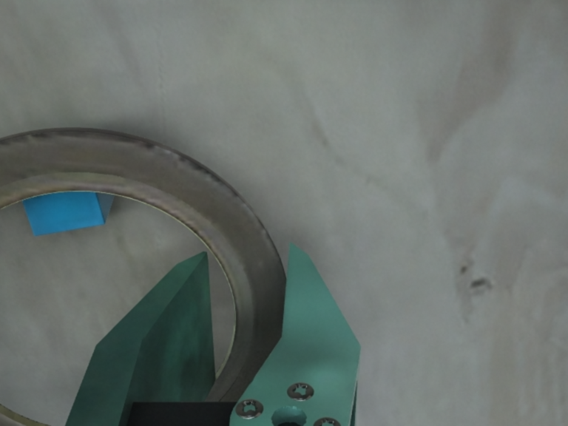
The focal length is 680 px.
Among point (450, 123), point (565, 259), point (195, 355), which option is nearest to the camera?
point (195, 355)

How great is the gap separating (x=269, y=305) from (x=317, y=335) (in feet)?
0.147

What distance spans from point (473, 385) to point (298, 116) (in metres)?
0.120

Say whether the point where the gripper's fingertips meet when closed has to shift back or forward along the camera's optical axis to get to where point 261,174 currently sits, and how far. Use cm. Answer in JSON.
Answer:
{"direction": "forward", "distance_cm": 2.0}

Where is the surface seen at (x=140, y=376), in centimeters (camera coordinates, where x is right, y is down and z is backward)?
(-2.8, 3.2, -13.6)

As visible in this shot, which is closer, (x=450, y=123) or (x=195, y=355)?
(x=195, y=355)

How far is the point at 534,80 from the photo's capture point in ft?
0.648

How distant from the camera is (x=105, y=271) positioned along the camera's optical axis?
0.212m

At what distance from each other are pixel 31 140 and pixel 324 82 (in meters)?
0.081

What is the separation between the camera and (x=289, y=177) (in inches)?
8.02

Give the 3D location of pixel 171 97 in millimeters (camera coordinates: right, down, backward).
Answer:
(-31, -32, -190)

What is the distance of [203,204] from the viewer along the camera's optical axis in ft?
0.542

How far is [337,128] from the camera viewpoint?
19.8 cm

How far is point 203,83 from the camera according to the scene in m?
0.189

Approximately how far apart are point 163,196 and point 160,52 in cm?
4.5

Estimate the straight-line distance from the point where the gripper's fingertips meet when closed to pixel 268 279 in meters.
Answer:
0.010

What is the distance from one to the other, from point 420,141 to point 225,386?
0.296ft

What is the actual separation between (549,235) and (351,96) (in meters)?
0.082

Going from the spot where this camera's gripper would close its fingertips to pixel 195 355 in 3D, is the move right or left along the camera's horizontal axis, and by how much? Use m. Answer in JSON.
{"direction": "left", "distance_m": 0.019}

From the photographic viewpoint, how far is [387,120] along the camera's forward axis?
0.199 meters

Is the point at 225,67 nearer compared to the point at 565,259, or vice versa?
the point at 225,67

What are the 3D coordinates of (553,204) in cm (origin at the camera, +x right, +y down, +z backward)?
(8.5, -0.3, -21.6)

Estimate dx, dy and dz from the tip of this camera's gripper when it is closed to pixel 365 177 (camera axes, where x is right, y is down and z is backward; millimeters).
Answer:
(27, -35, -24)

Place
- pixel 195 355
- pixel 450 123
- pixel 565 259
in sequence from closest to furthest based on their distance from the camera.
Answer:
pixel 195 355 < pixel 450 123 < pixel 565 259

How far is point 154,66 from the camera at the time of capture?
0.186m

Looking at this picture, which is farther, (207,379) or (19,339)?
(19,339)

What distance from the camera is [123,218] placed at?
205mm
